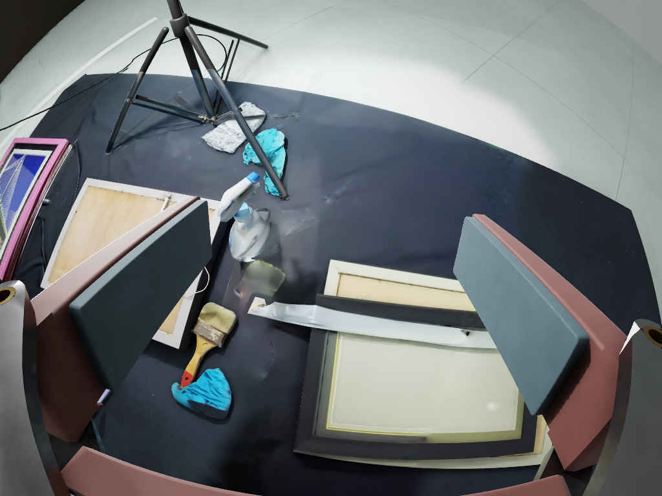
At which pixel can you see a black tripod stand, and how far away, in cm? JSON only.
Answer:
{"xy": [185, 36], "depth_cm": 52.1}

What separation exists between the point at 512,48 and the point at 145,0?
175.8 centimetres

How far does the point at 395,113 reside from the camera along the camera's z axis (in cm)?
78.0

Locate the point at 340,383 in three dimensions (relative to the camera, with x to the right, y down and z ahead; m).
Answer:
(0.016, 0.235, 0.527)

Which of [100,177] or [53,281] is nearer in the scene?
[53,281]

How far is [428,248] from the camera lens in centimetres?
64.1

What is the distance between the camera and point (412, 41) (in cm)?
92.3

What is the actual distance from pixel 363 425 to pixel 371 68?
0.908 metres

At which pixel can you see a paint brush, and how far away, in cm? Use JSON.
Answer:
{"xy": [223, 318], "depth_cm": 56.7}

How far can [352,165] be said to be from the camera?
714mm

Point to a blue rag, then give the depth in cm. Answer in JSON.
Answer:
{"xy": [205, 398], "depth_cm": 50.9}

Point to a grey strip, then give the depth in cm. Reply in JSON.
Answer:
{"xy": [430, 335], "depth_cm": 55.2}

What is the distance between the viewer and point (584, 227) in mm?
669

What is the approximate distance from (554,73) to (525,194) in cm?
69.7

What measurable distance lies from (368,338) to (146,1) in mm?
1846

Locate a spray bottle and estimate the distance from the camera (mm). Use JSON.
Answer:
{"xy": [246, 242], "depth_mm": 567}

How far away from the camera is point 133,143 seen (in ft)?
2.456

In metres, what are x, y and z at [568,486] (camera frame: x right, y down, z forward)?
(0.040, 0.041, 0.034)

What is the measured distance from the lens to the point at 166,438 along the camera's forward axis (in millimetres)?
491

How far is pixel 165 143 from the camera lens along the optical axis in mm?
744

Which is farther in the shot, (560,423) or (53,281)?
(53,281)

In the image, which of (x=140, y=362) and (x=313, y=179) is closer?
(x=140, y=362)
